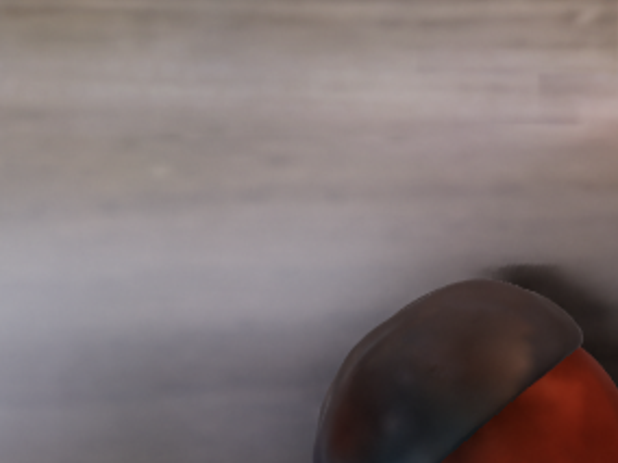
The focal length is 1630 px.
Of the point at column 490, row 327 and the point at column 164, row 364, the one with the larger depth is the point at column 164, row 364.
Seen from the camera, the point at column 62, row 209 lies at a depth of 0.257 m.
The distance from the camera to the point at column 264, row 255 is 0.256 m.
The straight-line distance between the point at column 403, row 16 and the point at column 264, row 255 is 0.043 m.
